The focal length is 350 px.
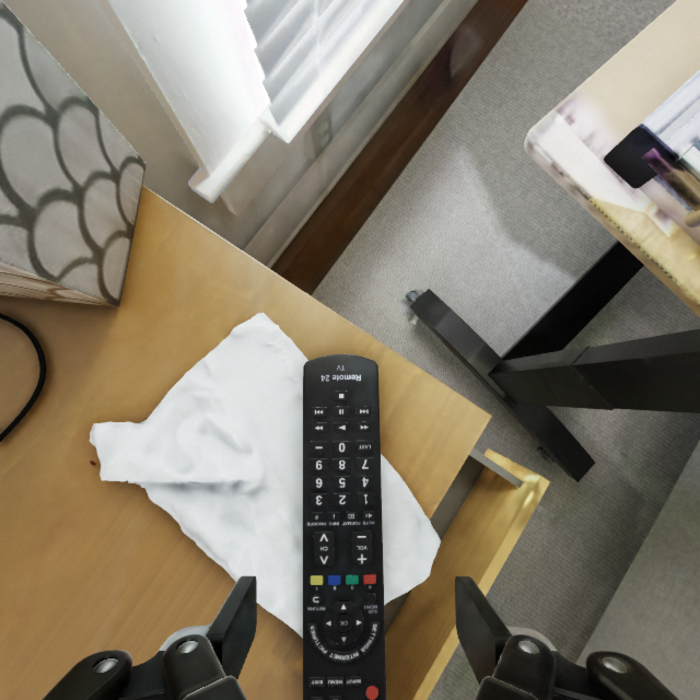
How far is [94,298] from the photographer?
0.23m

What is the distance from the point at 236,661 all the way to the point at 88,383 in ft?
0.69

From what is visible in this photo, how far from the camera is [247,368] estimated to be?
0.24 metres

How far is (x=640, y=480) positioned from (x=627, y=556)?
0.21 metres

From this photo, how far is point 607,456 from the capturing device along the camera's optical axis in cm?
97.9

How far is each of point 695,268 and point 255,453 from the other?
15.32 inches

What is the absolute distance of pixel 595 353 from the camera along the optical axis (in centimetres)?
54.8

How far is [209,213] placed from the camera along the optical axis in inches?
25.84

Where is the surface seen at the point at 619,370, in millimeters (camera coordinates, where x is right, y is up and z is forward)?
(386, -29, 496)

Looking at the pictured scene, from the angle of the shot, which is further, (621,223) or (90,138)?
(621,223)

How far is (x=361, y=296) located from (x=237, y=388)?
2.651 ft

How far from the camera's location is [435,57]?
1.12 meters

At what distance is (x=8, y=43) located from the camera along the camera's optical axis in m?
0.16

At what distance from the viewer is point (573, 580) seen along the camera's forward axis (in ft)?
3.09

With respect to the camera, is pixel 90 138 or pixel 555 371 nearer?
pixel 90 138

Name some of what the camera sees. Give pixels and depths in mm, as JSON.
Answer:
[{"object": "black remote", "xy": [353, 541], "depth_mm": 212}, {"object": "black power cord", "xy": [20, 418], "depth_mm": 236}]

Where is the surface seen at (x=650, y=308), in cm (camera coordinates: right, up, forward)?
(88.8, 12.1, 102.6)

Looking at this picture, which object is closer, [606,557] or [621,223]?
[621,223]
